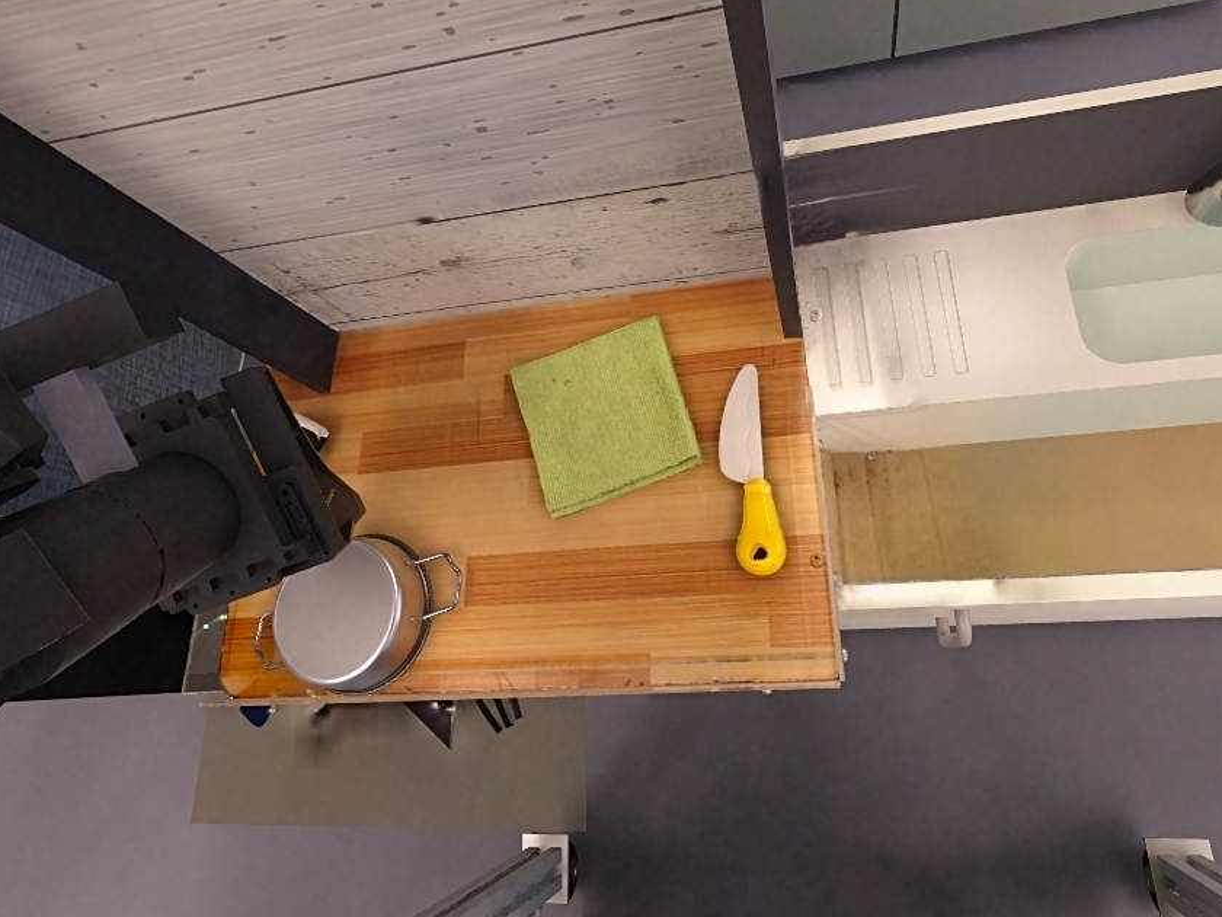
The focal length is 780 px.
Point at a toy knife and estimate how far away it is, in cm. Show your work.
Pixel: (745, 421)
Endpoints: (733, 385), (764, 574)
Size in the image = √((764 − 733)² + (574 − 385)²) = 192 px
Actual size ≈ 11.6 cm
Depth = focal length × actual size / size in the image = 780 × 11.6 / 192 = 47.1 cm
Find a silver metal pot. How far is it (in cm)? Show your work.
Pixel: (322, 620)
Endpoints: (281, 586), (427, 635)
Size in the image = √((427 − 281)² + (635 − 586)²) = 154 px
Actual size ≈ 9.5 cm
Depth = focal length × actual size / size in the image = 780 × 9.5 / 154 = 48.1 cm
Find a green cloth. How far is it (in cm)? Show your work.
Pixel: (614, 412)
Endpoints: (530, 442), (682, 392)
Size in the image = √((682 − 530)² + (442 − 392)²) = 160 px
Actual size ≈ 10.3 cm
Depth = focal length × actual size / size in the image = 780 × 10.3 / 160 = 50.2 cm
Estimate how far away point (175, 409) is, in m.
0.358
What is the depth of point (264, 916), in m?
0.959
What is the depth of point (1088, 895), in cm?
77.9
